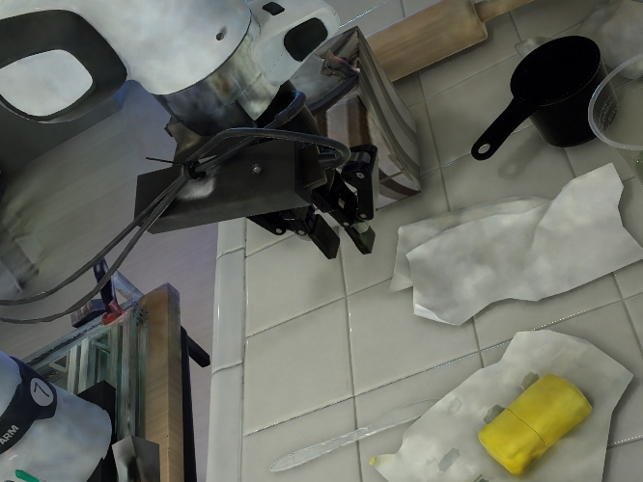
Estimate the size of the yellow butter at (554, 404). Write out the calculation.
True size ≈ 4.0 cm
Opposite edges: (530, 427), (574, 386)
Apparent size = √((574 - 530)² + (427 - 386)²) = 60 px
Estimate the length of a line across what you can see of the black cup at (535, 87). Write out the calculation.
True size ≈ 7.8 cm
Opposite edges: (530, 52), (543, 140)
Apparent size = √((543 - 530)² + (140 - 52)²) = 89 px
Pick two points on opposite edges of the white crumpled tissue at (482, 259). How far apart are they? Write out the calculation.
True size ≈ 19.9 cm
Opposite edges: (389, 288), (620, 217)
Apparent size = √((620 - 389)² + (288 - 217)²) = 242 px
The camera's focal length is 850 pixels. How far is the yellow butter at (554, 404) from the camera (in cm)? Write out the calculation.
Depth = focal length × true size / apparent size = 850 × 4.0 / 60 = 56.7 cm
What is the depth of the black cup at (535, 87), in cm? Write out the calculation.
Depth = focal length × true size / apparent size = 850 × 7.8 / 89 = 74.5 cm
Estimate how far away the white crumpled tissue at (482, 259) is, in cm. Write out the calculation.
Depth = focal length × true size / apparent size = 850 × 19.9 / 242 = 69.9 cm
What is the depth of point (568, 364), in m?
0.606
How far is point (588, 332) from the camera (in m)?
0.620
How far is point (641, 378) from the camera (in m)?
0.576
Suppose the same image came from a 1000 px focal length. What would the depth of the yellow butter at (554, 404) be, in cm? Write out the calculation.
Depth = focal length × true size / apparent size = 1000 × 4.0 / 60 = 66.7 cm
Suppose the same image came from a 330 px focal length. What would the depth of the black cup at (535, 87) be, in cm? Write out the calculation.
Depth = focal length × true size / apparent size = 330 × 7.8 / 89 = 28.9 cm
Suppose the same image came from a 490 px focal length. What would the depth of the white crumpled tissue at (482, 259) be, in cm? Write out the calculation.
Depth = focal length × true size / apparent size = 490 × 19.9 / 242 = 40.3 cm
